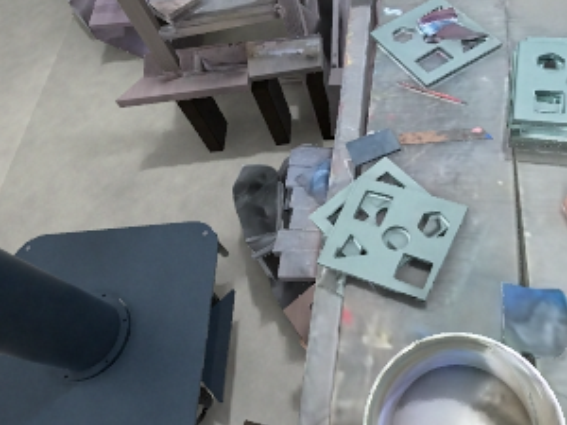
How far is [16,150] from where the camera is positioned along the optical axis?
1.799m

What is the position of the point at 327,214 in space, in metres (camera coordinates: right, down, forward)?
(0.053, 0.002, 0.491)

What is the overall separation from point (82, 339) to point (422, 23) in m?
0.809

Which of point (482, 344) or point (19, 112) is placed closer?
point (482, 344)

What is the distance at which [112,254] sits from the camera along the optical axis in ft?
3.579

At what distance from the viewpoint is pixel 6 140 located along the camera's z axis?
1842mm

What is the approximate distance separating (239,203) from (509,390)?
86.0cm

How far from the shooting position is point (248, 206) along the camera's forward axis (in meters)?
1.080

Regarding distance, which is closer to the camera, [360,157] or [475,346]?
[475,346]

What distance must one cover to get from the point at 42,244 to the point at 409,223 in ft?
3.324

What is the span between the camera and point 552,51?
1.527ft

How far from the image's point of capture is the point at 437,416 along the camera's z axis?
12.69 inches

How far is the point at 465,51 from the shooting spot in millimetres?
559

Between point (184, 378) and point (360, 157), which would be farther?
point (184, 378)

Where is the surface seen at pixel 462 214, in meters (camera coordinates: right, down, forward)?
(0.190, 0.002, 0.437)

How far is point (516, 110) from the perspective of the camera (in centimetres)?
43.9

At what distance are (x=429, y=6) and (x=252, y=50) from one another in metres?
0.680

